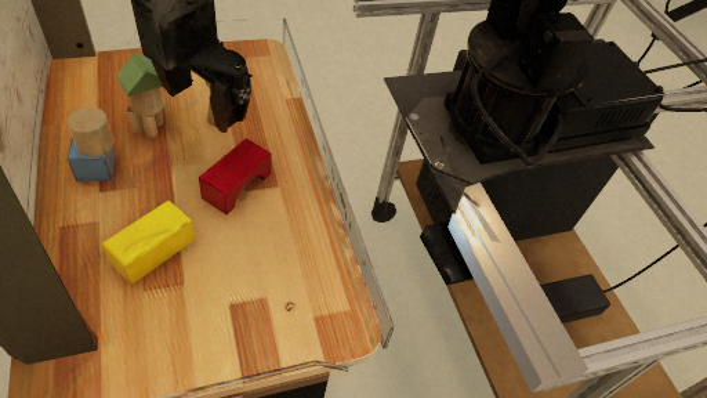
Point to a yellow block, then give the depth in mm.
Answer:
[133, 260], 393 mm

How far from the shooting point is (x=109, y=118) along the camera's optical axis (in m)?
0.515

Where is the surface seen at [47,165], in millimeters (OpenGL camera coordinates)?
(-266, 29, -471)

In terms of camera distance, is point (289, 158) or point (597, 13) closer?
point (289, 158)

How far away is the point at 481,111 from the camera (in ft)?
1.382

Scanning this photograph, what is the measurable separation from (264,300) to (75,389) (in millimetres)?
138

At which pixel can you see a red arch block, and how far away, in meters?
(234, 173), 0.453 meters

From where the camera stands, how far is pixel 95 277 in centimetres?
41.1

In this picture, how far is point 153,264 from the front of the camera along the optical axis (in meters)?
0.416

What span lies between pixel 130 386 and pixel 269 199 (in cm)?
18.5

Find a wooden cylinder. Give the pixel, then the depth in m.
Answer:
[83, 133], 0.424 m

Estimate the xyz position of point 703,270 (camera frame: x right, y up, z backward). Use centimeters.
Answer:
(32.2, -6.5, -49.8)

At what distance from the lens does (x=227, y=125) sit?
0.409 m

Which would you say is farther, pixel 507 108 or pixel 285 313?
pixel 507 108

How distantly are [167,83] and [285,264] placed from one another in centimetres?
17.1

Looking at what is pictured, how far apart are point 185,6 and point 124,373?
24.7 cm

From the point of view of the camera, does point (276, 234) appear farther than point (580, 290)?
No

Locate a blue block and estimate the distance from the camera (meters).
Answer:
(84,167), 0.451 meters

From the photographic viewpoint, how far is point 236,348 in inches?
15.32

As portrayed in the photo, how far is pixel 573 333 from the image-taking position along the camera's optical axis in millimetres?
850

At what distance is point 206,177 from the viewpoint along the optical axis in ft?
1.466
